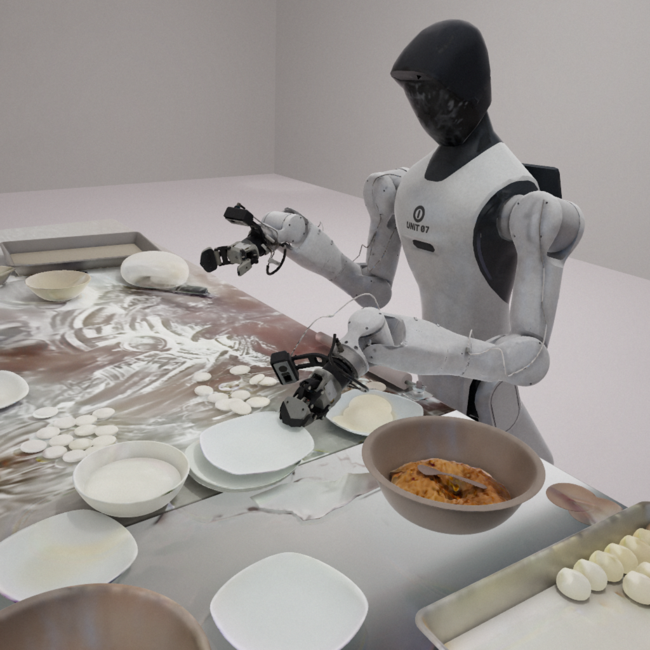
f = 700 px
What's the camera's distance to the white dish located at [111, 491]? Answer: around 1099mm
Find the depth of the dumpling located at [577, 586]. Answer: around 952mm
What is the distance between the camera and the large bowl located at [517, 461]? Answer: around 1177mm
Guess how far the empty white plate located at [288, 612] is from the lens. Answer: around 912mm
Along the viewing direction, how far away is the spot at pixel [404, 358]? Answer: around 1359mm
